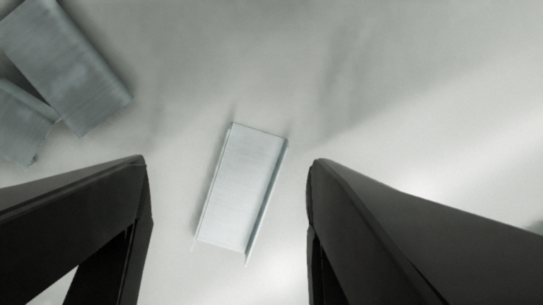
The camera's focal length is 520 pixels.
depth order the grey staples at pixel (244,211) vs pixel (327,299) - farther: the grey staples at pixel (244,211)
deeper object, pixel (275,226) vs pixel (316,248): pixel (275,226)
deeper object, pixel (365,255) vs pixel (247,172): pixel (247,172)
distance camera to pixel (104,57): 10.7 cm
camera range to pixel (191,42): 10.6 cm
